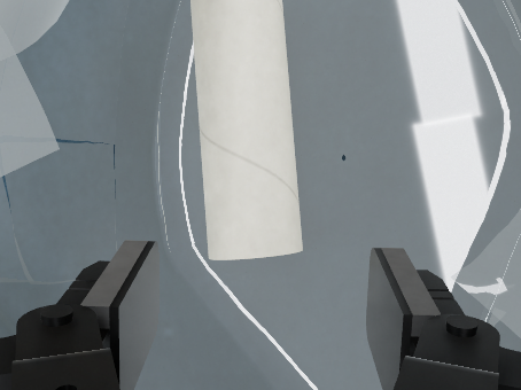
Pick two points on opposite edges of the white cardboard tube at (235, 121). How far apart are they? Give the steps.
True span ≈ 3.8 cm
Opposite edges: (199, 124), (291, 117)
Apparent span = √((291 − 199)² + (124 − 117)²) = 92 px
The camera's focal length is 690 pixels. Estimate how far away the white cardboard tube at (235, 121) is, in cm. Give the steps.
Depth = focal length × true span ÷ apparent span = 690 × 3.8 ÷ 92 = 28.5 cm
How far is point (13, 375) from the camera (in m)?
0.083
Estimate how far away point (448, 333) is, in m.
0.110
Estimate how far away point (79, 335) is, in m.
0.104
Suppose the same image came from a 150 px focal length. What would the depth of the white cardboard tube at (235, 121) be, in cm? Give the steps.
Depth = focal length × true span ÷ apparent span = 150 × 3.8 ÷ 92 = 6.2 cm
